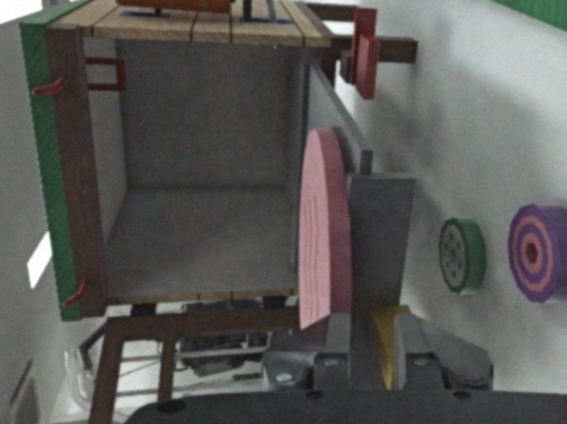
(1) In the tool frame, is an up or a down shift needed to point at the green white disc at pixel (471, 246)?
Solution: To aim directly at the green white disc at pixel (471, 246), the end effector must shift, in its own frame, up.
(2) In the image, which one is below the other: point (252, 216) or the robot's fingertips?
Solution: The robot's fingertips appear below point (252, 216) in the image.
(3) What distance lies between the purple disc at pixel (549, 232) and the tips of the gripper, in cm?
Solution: The fingertips are 7.1 centimetres from the purple disc at pixel (549, 232).
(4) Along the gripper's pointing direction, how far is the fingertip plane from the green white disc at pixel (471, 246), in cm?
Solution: That'd be 7.2 centimetres.
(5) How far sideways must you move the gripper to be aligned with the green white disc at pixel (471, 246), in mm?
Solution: 47 millimetres right, more or less.
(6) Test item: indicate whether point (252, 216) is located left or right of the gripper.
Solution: Confirmed: left.
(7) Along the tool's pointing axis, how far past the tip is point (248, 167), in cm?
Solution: 35.3 centimetres more.
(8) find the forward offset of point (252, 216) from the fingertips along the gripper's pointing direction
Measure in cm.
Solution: Point (252, 216) is 30.8 centimetres ahead.
